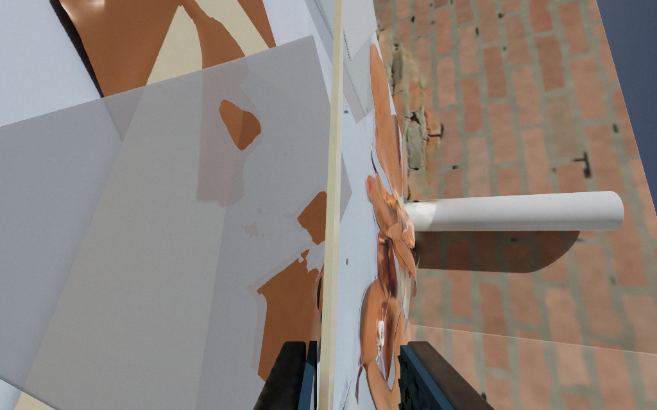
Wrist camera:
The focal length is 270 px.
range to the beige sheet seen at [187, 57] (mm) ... 108
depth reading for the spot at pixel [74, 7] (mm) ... 78
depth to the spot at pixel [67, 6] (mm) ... 77
